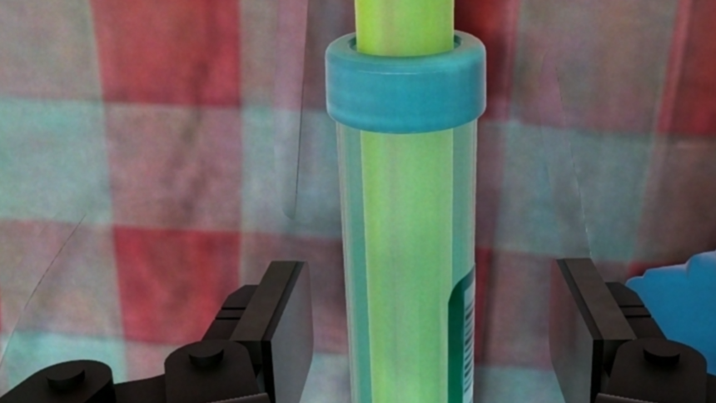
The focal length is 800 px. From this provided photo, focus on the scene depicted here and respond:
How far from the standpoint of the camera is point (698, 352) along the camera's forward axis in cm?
11.1

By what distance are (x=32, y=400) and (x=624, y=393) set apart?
78 millimetres

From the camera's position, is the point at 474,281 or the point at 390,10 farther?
the point at 474,281

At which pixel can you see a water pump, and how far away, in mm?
[421,281], 149 mm

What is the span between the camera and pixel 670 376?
10.5cm

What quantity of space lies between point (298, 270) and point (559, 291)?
4.9 cm

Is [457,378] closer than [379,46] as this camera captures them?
No

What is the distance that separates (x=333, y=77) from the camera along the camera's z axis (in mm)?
139

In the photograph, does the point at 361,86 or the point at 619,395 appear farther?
the point at 361,86

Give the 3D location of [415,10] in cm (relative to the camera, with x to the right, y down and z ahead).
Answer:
(1.0, -3.2, 13.3)

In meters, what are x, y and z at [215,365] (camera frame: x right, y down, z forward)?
(-0.020, 0.023, 0.114)

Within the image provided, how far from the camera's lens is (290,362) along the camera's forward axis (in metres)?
0.139

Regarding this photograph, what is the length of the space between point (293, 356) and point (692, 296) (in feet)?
0.281

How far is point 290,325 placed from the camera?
0.454 feet

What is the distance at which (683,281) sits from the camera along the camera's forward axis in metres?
0.169

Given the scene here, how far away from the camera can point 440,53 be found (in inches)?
5.30

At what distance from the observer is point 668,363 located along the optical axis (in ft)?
0.354

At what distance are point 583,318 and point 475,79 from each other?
0.044m
